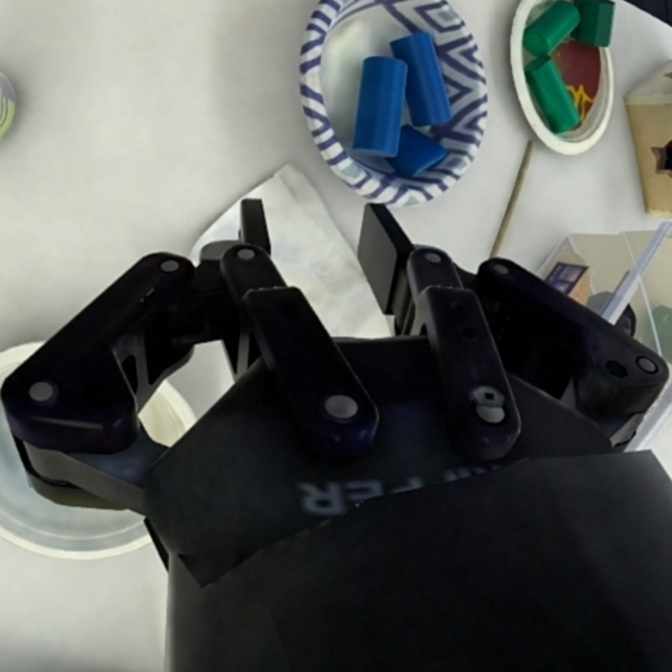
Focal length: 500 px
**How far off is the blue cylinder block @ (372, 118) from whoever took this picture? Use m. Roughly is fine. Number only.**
0.28

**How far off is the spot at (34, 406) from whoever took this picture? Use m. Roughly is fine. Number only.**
0.07

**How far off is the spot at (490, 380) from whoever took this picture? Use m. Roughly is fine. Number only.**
0.09

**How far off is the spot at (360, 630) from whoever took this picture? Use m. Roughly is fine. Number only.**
0.04

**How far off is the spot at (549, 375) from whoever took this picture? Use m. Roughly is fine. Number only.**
0.13

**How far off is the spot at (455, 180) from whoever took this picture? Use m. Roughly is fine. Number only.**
0.32

